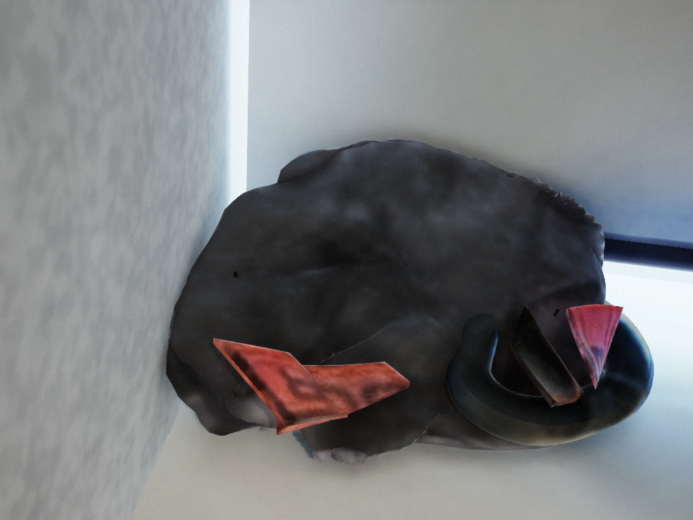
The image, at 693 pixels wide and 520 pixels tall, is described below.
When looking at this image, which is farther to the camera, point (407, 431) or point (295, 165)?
point (295, 165)

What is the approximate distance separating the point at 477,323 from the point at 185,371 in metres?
0.152

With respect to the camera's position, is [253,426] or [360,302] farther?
[360,302]

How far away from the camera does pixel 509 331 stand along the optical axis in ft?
1.271

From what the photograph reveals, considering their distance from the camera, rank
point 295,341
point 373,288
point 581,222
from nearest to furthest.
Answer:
point 295,341 → point 373,288 → point 581,222

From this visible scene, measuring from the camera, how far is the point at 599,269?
418 millimetres

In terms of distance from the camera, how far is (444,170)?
415 mm

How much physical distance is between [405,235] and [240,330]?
4.31 inches

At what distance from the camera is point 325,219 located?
1.258 feet

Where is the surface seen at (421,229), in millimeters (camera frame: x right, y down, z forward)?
(42, -17, 405)

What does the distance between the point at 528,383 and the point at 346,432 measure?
0.108m

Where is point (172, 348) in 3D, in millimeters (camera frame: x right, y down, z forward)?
(-82, 42, 342)

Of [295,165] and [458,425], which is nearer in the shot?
[458,425]

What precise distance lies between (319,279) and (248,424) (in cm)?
8.2

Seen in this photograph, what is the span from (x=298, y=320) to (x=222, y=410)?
57 mm

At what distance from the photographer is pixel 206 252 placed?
36.9 centimetres

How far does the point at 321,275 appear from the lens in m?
0.377

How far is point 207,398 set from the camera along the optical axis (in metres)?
0.338

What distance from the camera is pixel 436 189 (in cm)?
41.1

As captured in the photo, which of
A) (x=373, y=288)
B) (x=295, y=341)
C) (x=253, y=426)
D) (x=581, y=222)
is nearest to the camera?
(x=253, y=426)

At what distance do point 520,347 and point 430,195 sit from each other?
0.098m

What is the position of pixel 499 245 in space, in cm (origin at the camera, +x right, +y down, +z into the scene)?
(8.5, -0.8, 40.3)

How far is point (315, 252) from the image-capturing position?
39.0 cm
